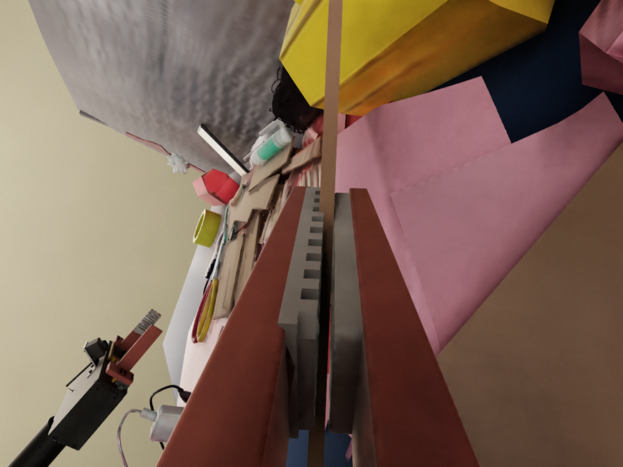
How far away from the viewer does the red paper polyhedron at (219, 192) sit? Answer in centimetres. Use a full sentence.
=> The red paper polyhedron at (219, 192) has a depth from the camera of 83.2 cm.
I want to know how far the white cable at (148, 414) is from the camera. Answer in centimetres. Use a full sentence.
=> The white cable at (148, 414) lies at roughly 42.4 cm from the camera.
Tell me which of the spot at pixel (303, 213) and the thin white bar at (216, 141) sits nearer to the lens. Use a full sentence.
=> Checking the spot at pixel (303, 213) against the thin white bar at (216, 141), the one with less depth is the spot at pixel (303, 213).
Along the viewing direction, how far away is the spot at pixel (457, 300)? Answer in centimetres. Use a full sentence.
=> The depth at the spot at pixel (457, 300) is 17.0 cm.
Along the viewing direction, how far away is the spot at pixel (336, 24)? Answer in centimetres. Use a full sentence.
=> Along the camera's viewing axis, the spot at pixel (336, 24) is 6.3 cm out.
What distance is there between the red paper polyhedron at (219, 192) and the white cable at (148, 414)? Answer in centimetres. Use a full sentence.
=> The 3D distance between the red paper polyhedron at (219, 192) and the white cable at (148, 414) comes to 52.5 cm.
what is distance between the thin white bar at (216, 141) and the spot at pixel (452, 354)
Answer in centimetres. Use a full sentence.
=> The actual distance between the thin white bar at (216, 141) and the spot at pixel (452, 354) is close to 71.2 cm.
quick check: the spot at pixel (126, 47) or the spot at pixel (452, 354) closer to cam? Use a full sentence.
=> For the spot at pixel (126, 47) versus the spot at pixel (452, 354), closer to the camera is the spot at pixel (452, 354).
